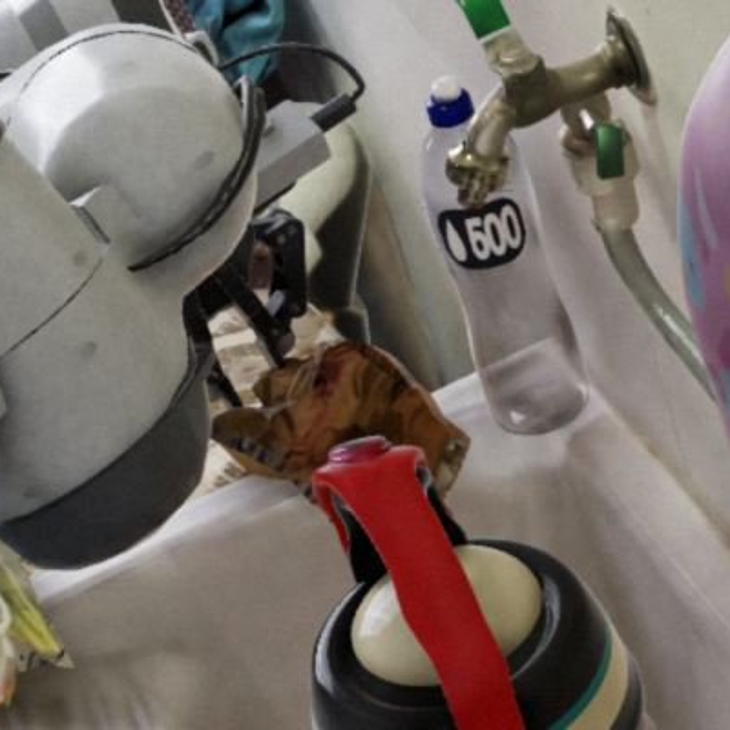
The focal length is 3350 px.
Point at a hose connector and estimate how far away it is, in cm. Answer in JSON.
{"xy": [614, 198], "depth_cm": 151.2}
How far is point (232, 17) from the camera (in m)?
2.183
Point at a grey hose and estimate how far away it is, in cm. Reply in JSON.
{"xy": [685, 340], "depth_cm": 151.7}
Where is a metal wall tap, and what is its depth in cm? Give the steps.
Location: (513, 101)
Edge pixels: (445, 168), (647, 58)
Size in the image = sqrt((647 - 445)^2 + (168 - 58)^2) = 230 px
True size: about 10.1 cm
Depth = focal length * true size / size in the image = 3350 * 10.1 / 230 = 147.1 cm
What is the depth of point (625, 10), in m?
1.469
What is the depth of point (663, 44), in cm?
143.6
